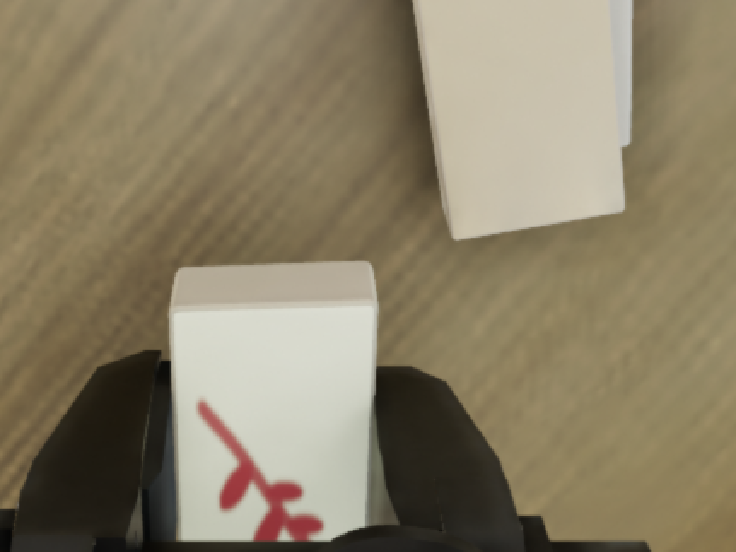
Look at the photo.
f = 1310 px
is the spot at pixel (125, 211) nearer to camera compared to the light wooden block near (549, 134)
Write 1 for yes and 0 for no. 0
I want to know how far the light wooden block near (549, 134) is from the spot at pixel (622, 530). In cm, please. 10.8 centimetres
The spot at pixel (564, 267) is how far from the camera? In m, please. 0.258 metres
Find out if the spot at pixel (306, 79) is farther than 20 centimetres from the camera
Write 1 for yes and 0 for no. 1
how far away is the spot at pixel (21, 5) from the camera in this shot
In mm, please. 230 millimetres
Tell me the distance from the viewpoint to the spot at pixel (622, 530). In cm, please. 28.5 centimetres
